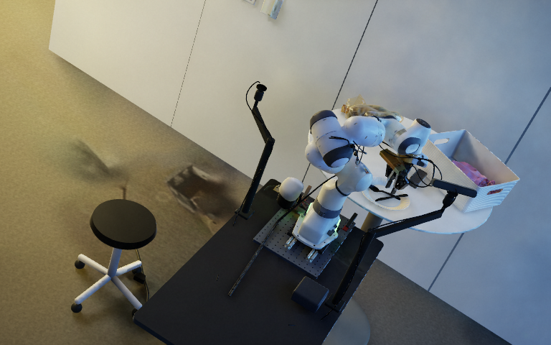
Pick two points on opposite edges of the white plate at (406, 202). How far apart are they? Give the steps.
Real span ≈ 20.7 cm
Edges: (363, 195), (409, 205)
Apparent span = √((409 − 363)² + (205 − 195)²) = 47 px
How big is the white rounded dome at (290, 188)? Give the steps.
Real span ≈ 14.3 cm
Edges: (286, 209), (293, 177)
Apparent span = √((293 − 286)² + (209 − 177)²) = 33 px
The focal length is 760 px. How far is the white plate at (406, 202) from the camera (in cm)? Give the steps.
Depth = focal length × real span ÷ apparent span = 760 × 20.7 ÷ 47 = 334.7 cm
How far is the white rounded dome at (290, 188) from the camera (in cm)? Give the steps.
Depth = focal length × real span ÷ apparent span = 760 × 14.3 ÷ 33 = 329.3 cm
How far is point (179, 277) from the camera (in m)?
2.823
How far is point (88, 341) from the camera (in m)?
3.575
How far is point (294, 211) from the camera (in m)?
3.334
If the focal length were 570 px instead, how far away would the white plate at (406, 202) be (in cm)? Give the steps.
Depth = focal length × real span ÷ apparent span = 570 × 20.7 ÷ 47 = 251.0 cm
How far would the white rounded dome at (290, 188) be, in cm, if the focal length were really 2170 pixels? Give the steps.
Depth = focal length × real span ÷ apparent span = 2170 × 14.3 ÷ 33 = 940.3 cm
